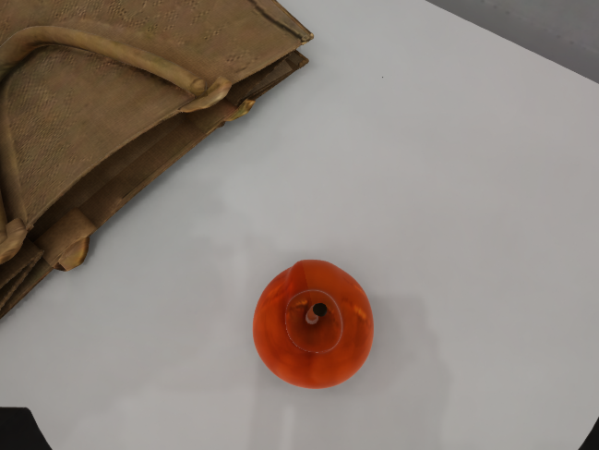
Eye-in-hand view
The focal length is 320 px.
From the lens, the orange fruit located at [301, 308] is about 172 mm away.
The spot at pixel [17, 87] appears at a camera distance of 274 mm.
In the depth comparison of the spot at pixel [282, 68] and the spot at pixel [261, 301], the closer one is the spot at pixel [261, 301].
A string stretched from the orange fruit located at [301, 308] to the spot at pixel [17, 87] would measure 293 mm.
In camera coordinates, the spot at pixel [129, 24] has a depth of 284 mm.
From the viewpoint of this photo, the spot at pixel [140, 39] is 279 mm away.
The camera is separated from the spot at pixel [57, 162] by 240 mm.
